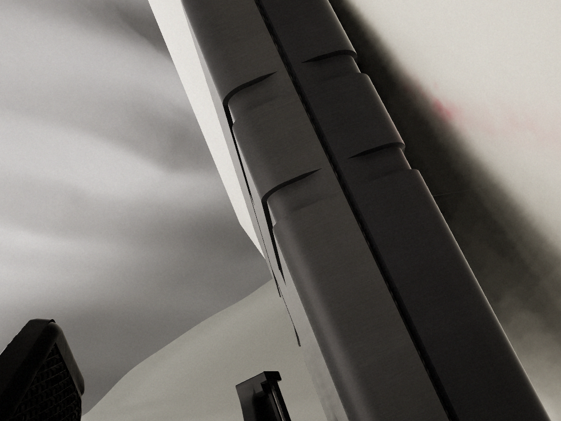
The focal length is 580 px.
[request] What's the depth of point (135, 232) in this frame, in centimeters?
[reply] Point (135, 232) sits about 139.0 centimeters away.
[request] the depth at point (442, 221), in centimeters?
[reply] It's about 17.5 centimeters away.
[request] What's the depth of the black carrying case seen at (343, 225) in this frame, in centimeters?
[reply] 17.3 centimeters.
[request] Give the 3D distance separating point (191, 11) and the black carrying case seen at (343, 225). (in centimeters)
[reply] Roughly 10.1 centimeters.
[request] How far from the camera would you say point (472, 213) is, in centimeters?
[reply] That's 23.1 centimeters.
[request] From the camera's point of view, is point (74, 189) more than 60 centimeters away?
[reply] yes
